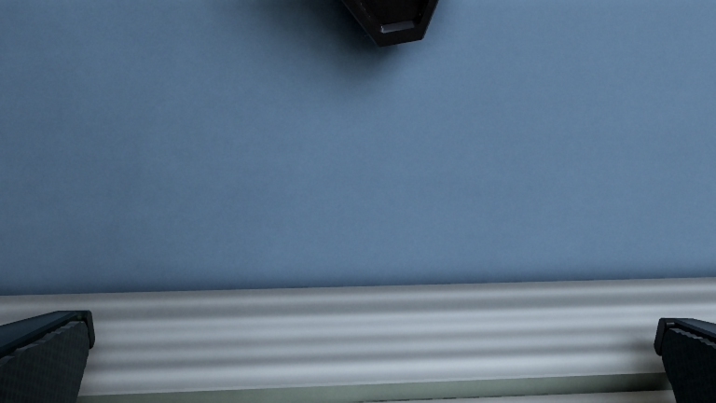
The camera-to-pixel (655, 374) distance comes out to 0.109 meters.
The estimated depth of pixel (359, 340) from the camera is 0.112 meters.
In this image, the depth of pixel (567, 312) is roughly 0.118 meters.
